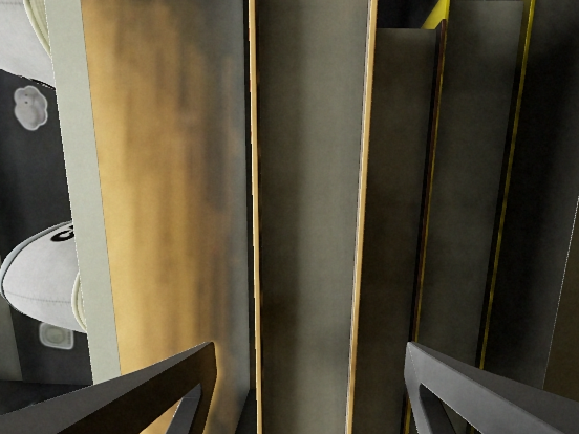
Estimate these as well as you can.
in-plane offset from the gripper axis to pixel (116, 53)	86 mm left; 110 mm up
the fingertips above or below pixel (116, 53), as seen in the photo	below
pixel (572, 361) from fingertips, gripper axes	104 mm right; 11 mm down; 13 mm forward
